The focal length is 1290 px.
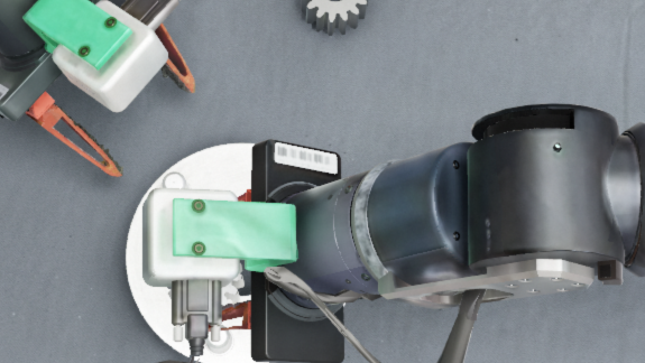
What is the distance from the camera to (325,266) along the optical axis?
58.7cm

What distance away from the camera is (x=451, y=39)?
811 mm

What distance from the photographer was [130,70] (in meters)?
0.629

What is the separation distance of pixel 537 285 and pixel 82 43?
0.846 ft

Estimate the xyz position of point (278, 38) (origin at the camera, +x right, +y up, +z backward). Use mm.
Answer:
(-27, 90, -808)

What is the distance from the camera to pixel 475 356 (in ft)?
2.504

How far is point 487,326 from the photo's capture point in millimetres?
768

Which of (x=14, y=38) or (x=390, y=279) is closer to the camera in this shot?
(x=390, y=279)

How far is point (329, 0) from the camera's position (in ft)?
2.585

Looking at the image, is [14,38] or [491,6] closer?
[14,38]

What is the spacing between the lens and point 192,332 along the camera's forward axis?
574mm

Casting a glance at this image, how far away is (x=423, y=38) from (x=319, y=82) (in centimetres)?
7.2

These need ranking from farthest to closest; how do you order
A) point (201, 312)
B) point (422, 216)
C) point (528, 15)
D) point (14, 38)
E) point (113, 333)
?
point (528, 15)
point (113, 333)
point (14, 38)
point (201, 312)
point (422, 216)

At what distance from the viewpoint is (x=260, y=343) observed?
2.003 feet

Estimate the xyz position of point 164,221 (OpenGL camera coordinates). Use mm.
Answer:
(-71, -18, -581)

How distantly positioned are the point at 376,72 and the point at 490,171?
30.3cm

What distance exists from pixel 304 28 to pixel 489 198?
12.93 inches

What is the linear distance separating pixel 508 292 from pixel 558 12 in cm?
32.2

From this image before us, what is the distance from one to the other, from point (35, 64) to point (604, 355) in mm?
370

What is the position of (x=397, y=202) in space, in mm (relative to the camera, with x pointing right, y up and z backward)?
(32, -9, -548)

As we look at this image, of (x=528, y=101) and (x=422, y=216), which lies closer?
(x=422, y=216)

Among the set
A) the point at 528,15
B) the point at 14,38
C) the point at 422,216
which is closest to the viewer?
the point at 422,216

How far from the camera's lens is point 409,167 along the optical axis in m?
0.555
